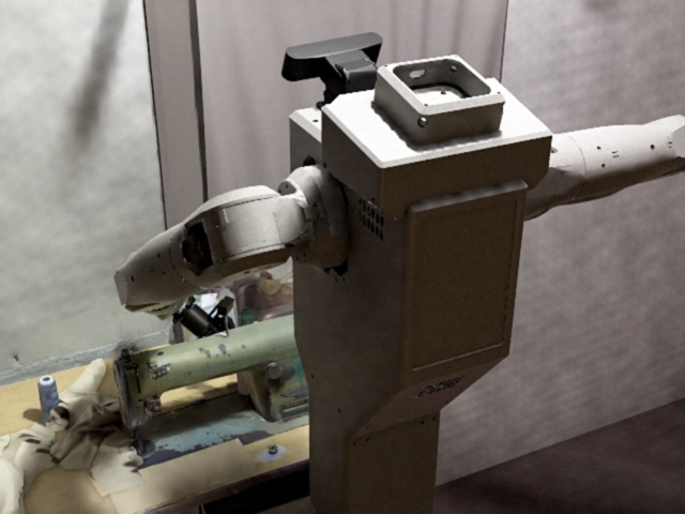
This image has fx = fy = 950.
- the crumpled beige fabric at (75, 411) depth estimate: 2.09 metres
- farther item, point (419, 178) vs the green sewing machine at (259, 420): the green sewing machine at (259, 420)
- distance the crumpled beige fabric at (75, 411) to point (195, 310): 0.34 metres
- point (247, 465) camera depth: 2.01 metres
- farther object (point (442, 72) | the blue grey thread cone at (49, 395)): the blue grey thread cone at (49, 395)
- viewer distance to point (419, 109): 1.17 metres
